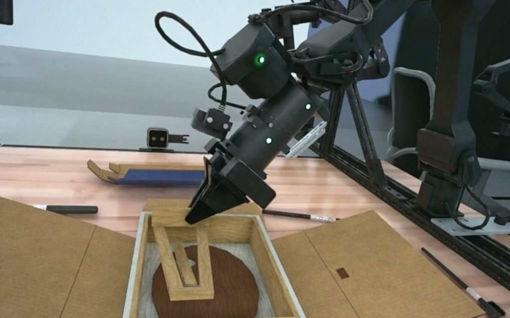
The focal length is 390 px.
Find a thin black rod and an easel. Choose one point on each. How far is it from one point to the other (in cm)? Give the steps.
Thin black rod: at (281, 212), depth ≈ 63.1 cm
Easel: at (163, 215), depth ≈ 44.8 cm
Offset across the image ≈ 15.1 cm
Depth offset = 63.1 − 44.8 = 18.3 cm
Total distance = √(offset across the image² + depth offset²) = √(15.1² + 18.3²) = 23.7 cm
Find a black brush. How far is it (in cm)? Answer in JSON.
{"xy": [491, 311], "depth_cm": 45.2}
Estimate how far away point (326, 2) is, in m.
1.08
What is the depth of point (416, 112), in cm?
178.4
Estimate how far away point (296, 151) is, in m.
0.97
